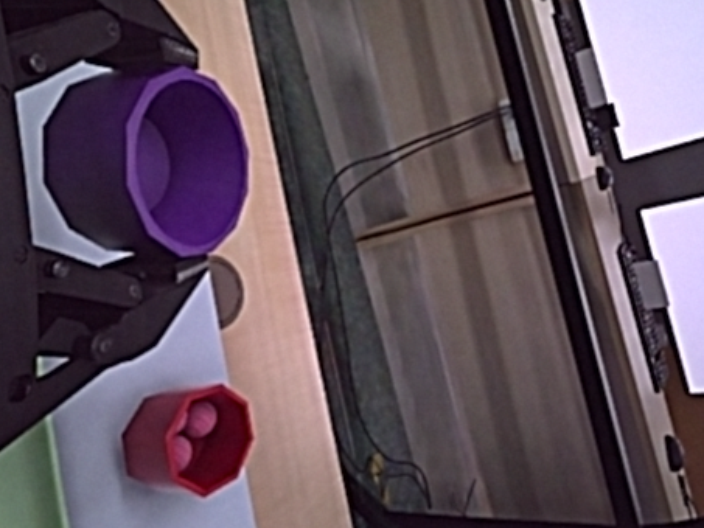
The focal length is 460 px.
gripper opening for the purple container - 2.5 inches
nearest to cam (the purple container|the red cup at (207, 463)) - The purple container
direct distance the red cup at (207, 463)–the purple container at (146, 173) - 6.5 inches
